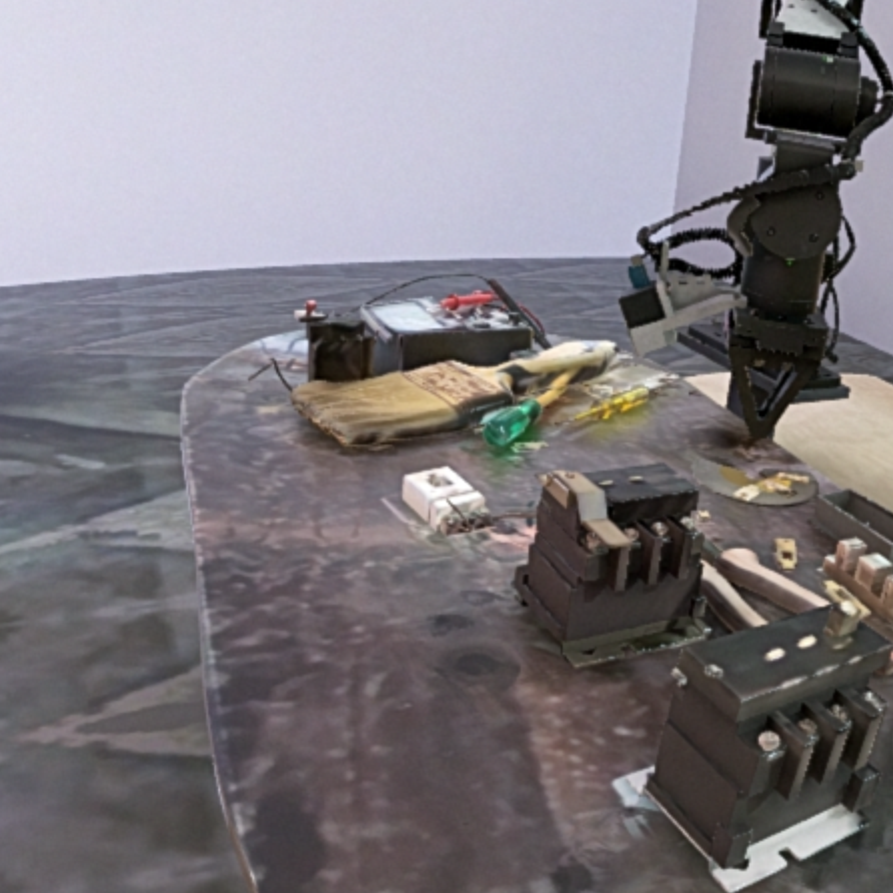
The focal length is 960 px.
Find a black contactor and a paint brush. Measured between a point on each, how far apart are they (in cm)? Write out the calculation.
Black contactor: at (781, 733), depth ≈ 33.9 cm
Paint brush: at (365, 411), depth ≈ 71.4 cm
Gap in the image plane ≈ 27.0 cm
Depth gap = 71.4 - 33.9 = 37.5 cm
Distance = √(gap in the image plane² + depth gap²) = √(27.0² + 37.5²) = 46.2 cm
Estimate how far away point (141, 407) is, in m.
2.080
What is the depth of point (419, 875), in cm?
34.2
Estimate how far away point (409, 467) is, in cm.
68.6
